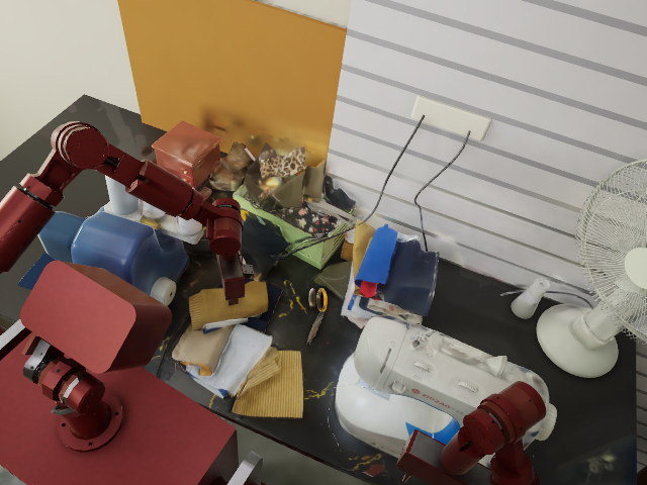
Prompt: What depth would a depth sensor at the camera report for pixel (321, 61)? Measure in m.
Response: 1.29 m

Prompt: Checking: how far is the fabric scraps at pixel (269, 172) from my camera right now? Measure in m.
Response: 1.42 m

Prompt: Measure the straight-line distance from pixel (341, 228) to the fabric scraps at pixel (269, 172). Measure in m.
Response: 0.25 m

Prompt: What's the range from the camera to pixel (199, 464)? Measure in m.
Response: 0.57 m

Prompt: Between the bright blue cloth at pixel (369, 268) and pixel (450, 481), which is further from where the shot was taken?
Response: the bright blue cloth at pixel (369, 268)

